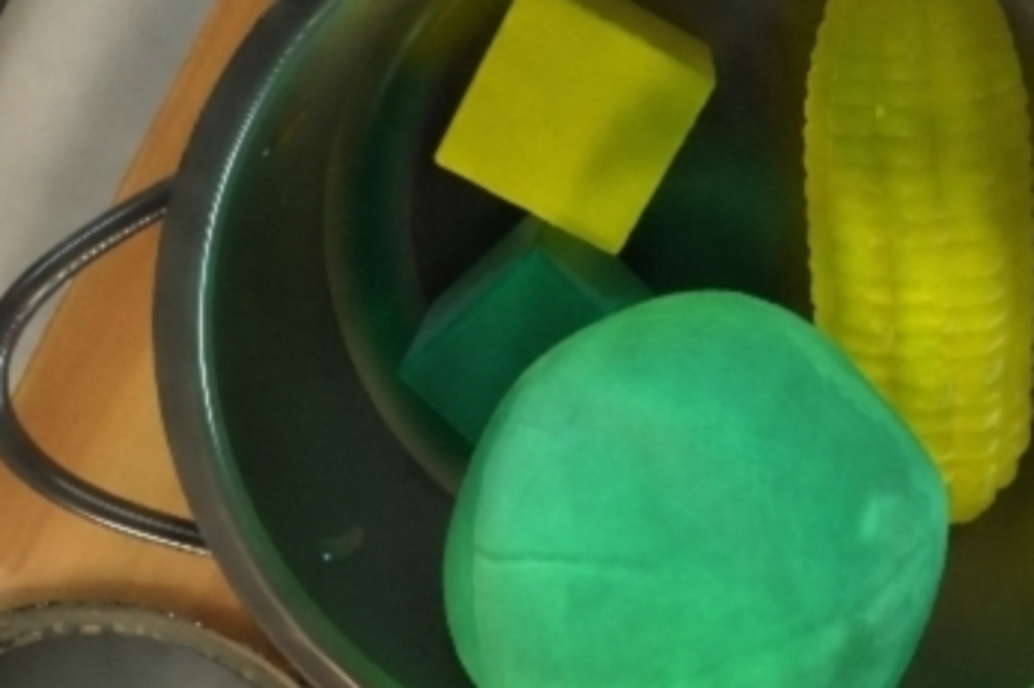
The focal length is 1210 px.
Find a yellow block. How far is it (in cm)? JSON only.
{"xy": [603, 129], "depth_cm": 16.5}
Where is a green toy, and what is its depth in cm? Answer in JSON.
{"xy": [668, 528], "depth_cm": 13.6}
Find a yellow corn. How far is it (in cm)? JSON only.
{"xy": [892, 93], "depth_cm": 16.1}
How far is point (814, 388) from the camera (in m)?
0.15
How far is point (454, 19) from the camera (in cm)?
19.0
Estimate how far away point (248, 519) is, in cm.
15.2
